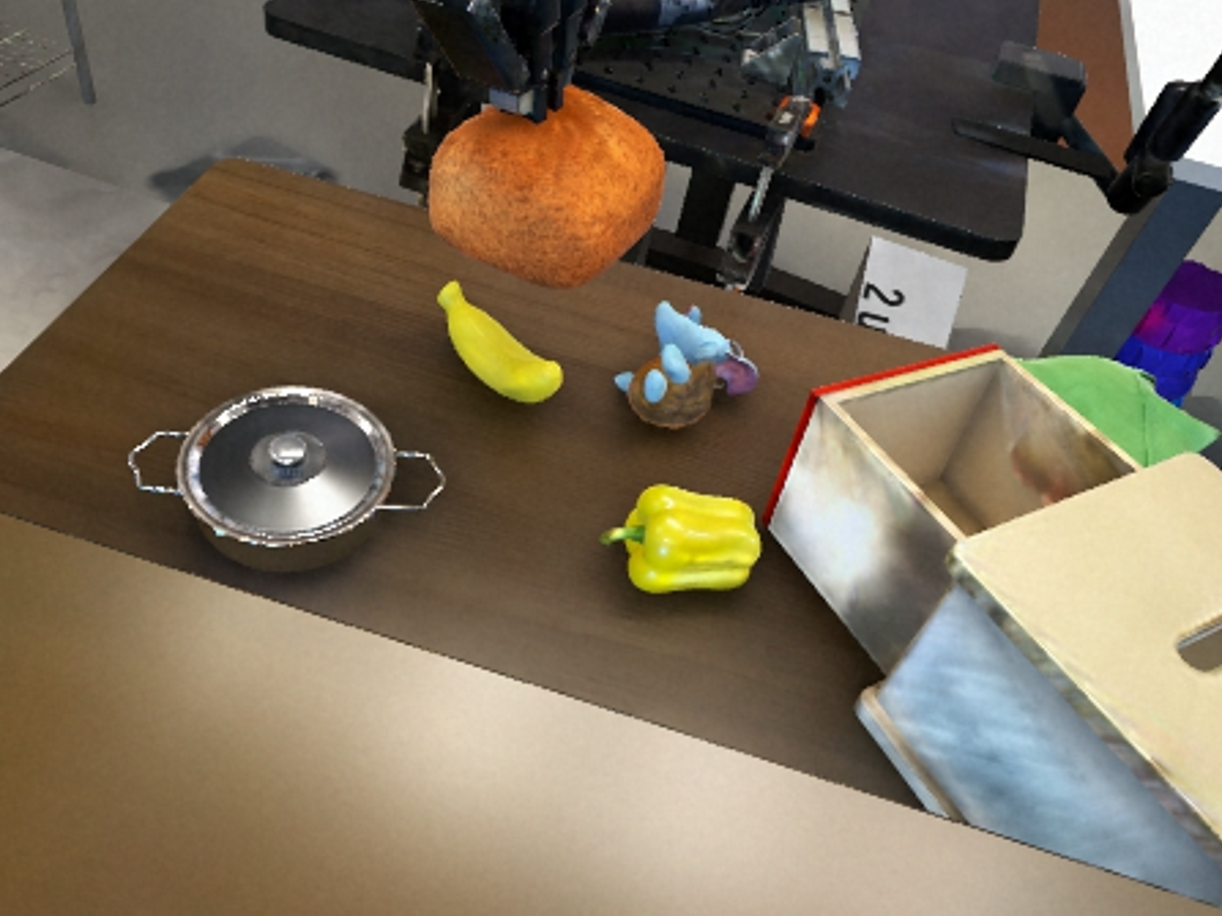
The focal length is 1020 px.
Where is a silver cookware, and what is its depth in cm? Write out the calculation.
Position in the image: (307, 477)
Edges: (186, 466), (384, 466)
Apparent size = 384 - 186 = 198 px
Actual size: about 9.0 cm
Distance = focal length * actual size / apparent size = 1020 * 9.0 / 198 = 46.4 cm
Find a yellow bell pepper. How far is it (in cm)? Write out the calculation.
Position in the image: (701, 556)
Edges: (598, 538), (759, 538)
Apparent size = 759 - 598 = 161 px
Actual size: about 7.4 cm
Distance = focal length * actual size / apparent size = 1020 * 7.4 / 161 = 46.9 cm
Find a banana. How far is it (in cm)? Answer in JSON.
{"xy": [528, 384], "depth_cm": 53.1}
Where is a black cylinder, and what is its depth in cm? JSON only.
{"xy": [654, 4], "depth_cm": 77.9}
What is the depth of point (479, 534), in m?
0.499
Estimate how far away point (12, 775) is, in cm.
26.3
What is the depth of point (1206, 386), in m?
1.797
